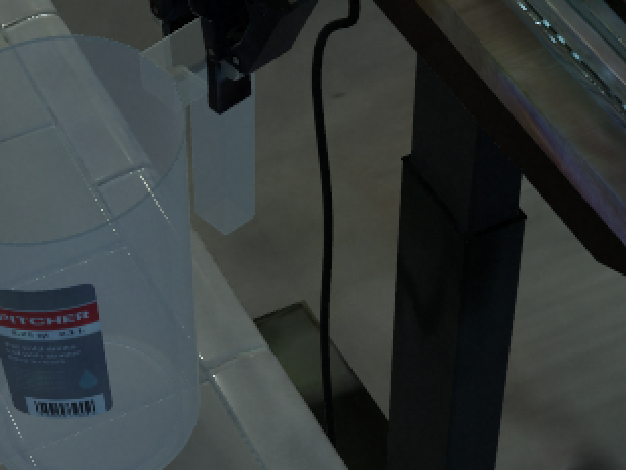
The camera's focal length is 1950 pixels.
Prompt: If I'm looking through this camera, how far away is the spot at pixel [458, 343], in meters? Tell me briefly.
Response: Maybe 1.68m.

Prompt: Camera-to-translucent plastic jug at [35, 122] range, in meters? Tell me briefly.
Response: Its depth is about 0.95m.

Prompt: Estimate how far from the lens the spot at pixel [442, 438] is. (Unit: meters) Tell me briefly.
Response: The spot at pixel [442, 438] sits about 1.79m away.

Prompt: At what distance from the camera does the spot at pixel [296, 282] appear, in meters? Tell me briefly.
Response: The depth is 2.32m.

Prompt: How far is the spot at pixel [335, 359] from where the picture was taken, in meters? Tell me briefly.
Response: Estimated at 2.13m.

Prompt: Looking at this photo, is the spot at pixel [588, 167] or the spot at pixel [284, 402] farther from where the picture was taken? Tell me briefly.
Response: My answer is the spot at pixel [588, 167].

